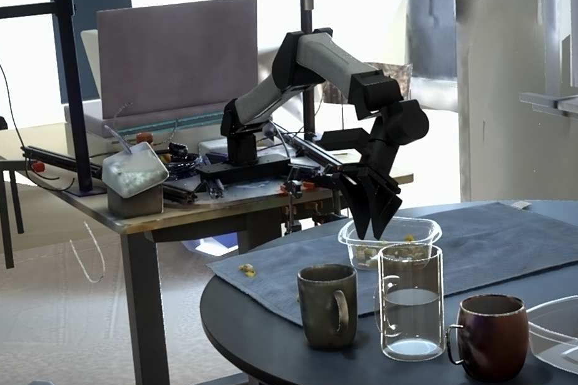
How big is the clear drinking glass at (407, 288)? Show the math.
Real size ~ 17.1 cm
Endpoints: (406, 243), (410, 361)
Size in pixels = sqrt((410 - 406)**2 + (361 - 243)**2) = 118 px
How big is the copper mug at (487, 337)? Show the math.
Real size ~ 12.5 cm
Endpoints: (487, 294), (487, 382)
Size in pixels = 382 - 294 = 88 px
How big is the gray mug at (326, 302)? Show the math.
Real size ~ 13.1 cm
Endpoints: (326, 263), (328, 348)
Size in pixels = sqrt((328 - 326)**2 + (348 - 263)**2) = 85 px
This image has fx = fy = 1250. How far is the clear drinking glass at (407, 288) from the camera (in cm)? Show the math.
Depth = focal length * real size / size in pixels = 1250 * 17.1 / 118 = 181.1 cm
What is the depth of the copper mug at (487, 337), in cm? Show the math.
Depth = focal length * real size / size in pixels = 1250 * 12.5 / 88 = 177.6 cm
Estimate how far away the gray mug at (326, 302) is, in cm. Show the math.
Depth = focal length * real size / size in pixels = 1250 * 13.1 / 85 = 192.6 cm
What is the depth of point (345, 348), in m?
1.819
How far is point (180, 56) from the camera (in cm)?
289.5
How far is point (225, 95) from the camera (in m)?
2.984
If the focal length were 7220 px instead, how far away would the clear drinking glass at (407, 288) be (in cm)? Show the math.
Depth = focal length * real size / size in pixels = 7220 * 17.1 / 118 = 1046.3 cm
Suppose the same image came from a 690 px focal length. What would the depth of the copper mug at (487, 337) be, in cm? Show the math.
Depth = focal length * real size / size in pixels = 690 * 12.5 / 88 = 98.0 cm
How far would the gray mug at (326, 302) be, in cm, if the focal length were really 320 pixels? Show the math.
Depth = focal length * real size / size in pixels = 320 * 13.1 / 85 = 49.3 cm
